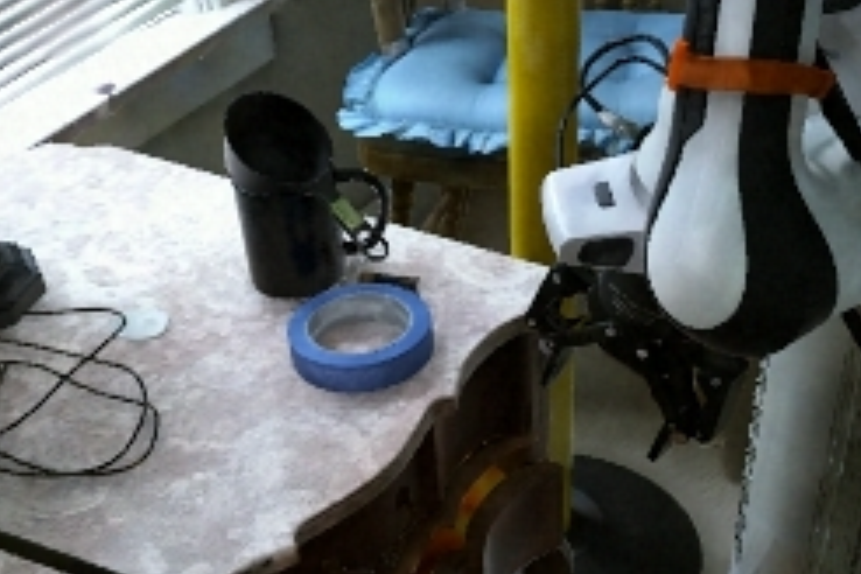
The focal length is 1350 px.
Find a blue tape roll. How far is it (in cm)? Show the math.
Position in the image: (334, 372)
Edges: (287, 337), (433, 337)
Size in pixels = 433 - 287 = 146 px
Real size ≈ 10.9 cm
Depth = focal length · real size / size in pixels = 1350 · 10.9 / 146 = 100.8 cm
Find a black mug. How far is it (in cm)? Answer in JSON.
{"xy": [302, 229], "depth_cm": 104.7}
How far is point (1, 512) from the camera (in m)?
0.94
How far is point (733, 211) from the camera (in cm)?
62.3
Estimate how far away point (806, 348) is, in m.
1.06
